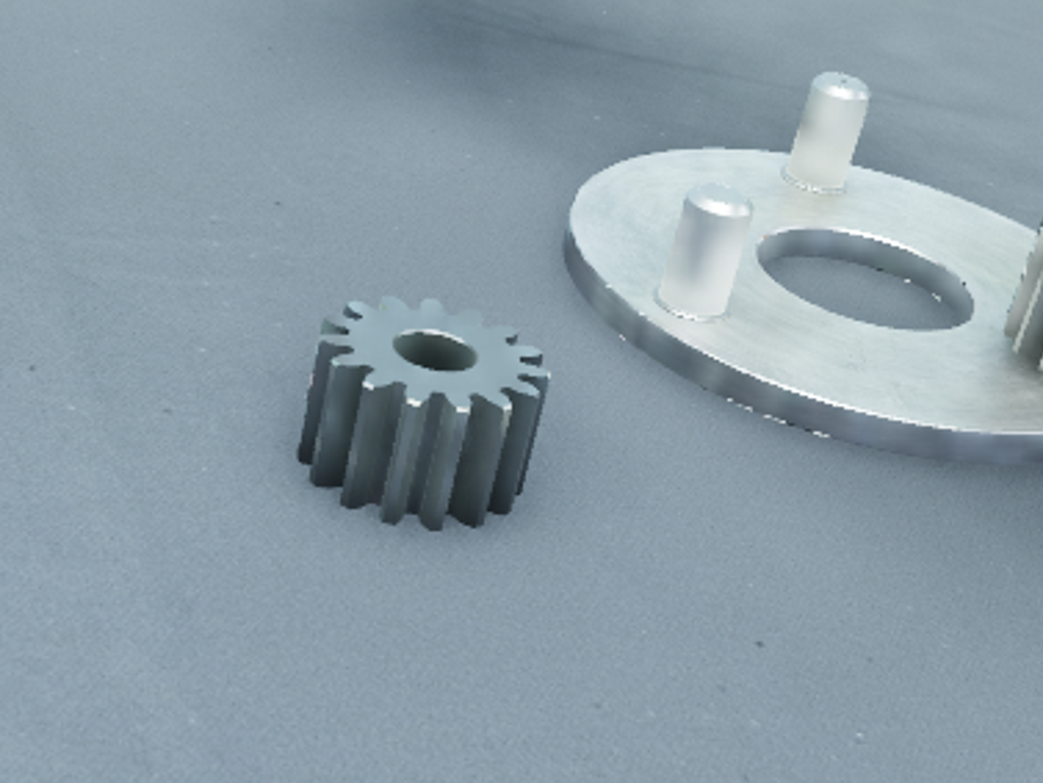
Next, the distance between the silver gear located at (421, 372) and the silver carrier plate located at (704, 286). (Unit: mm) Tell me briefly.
My estimate is 101 millimetres.
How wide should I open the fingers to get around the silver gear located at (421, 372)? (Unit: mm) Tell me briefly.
Looks like 41 millimetres.
